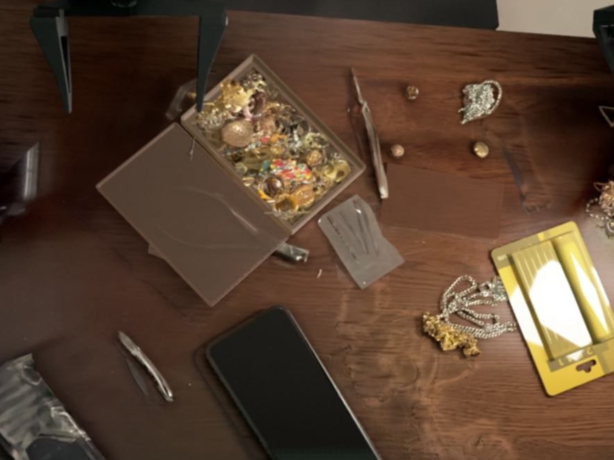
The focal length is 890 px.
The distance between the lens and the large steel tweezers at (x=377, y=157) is 79 cm.
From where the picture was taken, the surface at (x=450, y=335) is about 77 cm away.
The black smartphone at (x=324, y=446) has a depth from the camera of 75 cm.
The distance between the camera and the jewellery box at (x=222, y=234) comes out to 76 cm.
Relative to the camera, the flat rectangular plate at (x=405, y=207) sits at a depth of 80 cm.
